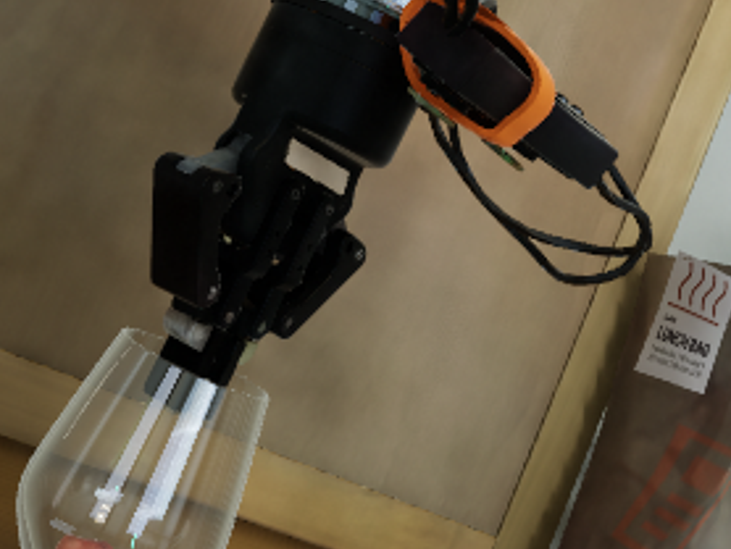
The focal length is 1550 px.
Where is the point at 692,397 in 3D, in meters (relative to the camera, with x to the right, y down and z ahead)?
(0.199, 0.075, 0.954)

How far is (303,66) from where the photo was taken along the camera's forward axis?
615 mm

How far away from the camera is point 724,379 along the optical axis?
941mm

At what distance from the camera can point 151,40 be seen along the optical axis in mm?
865

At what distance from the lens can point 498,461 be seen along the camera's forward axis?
3.353 feet

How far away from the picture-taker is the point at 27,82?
0.836 m

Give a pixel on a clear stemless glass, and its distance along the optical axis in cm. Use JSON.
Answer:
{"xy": [177, 434], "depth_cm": 62.2}

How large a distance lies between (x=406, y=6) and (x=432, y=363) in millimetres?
425

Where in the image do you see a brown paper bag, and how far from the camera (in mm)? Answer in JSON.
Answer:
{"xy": [677, 500], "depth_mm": 924}

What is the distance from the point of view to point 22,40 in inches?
32.73

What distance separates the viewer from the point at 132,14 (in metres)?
0.858

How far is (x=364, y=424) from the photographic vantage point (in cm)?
97.0

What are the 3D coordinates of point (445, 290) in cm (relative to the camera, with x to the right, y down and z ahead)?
(5.1, 1.0, 98.3)
